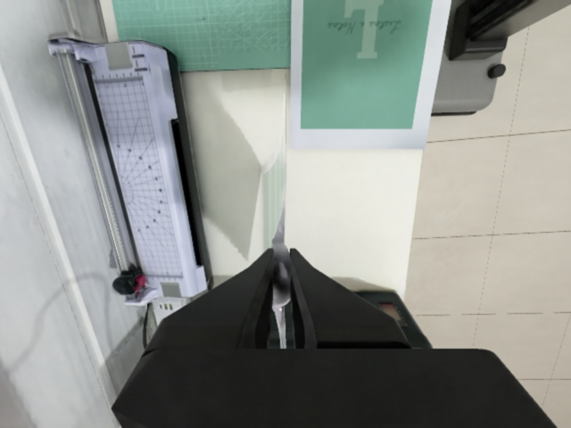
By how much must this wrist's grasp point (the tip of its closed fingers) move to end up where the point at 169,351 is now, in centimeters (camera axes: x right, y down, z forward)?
(-2.0, 0.2, -8.2)

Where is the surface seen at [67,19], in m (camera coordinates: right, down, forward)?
(-0.336, -0.300, 0.355)

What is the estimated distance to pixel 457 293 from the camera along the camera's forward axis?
128.3 cm

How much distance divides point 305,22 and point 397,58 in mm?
138

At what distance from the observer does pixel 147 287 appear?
1.296 ft

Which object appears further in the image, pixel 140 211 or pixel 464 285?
pixel 464 285

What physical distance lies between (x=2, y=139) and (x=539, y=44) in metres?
1.619

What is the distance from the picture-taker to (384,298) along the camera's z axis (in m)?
0.421

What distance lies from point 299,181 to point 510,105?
120.0 centimetres

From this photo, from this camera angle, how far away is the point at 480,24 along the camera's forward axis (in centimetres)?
66.5

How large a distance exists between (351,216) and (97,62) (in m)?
0.425

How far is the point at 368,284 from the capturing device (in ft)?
1.447

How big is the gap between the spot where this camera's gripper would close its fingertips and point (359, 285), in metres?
0.364

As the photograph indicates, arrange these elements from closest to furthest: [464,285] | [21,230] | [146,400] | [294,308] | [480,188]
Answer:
[146,400] → [294,308] → [21,230] → [480,188] → [464,285]

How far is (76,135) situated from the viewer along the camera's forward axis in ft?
1.178

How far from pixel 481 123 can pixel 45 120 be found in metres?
1.420

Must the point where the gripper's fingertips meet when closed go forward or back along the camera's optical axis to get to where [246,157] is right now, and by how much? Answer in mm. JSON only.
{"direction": "forward", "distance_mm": 262}

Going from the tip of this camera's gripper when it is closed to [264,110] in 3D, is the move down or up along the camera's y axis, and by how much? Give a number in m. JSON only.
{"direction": "up", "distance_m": 0.187}

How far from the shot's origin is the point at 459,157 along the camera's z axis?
108.3cm

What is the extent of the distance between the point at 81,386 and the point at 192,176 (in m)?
0.370

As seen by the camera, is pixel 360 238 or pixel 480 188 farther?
pixel 480 188

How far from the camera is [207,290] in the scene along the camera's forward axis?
0.469 metres

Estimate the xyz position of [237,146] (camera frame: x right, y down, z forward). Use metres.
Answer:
(-0.079, -0.111, 0.384)

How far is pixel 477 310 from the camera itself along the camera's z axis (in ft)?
4.279

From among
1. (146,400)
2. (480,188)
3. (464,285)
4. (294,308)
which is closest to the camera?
(146,400)

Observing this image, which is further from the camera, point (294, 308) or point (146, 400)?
point (294, 308)

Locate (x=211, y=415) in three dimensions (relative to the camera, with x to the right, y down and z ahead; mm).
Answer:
(-12, 33, 38)
